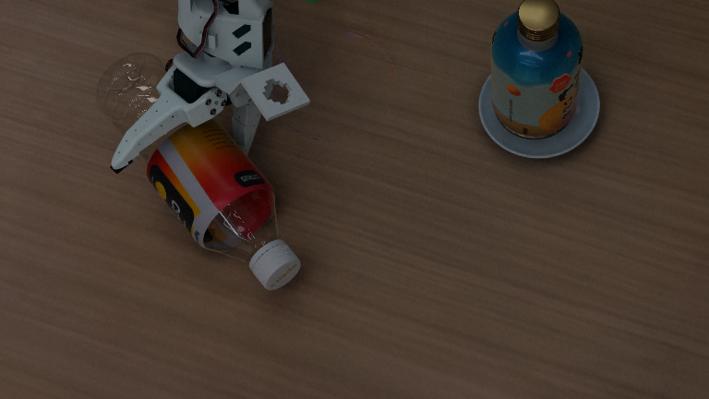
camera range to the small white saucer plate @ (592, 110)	1.26 m
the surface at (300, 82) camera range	1.31 m
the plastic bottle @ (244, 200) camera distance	1.20 m
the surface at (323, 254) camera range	1.24 m
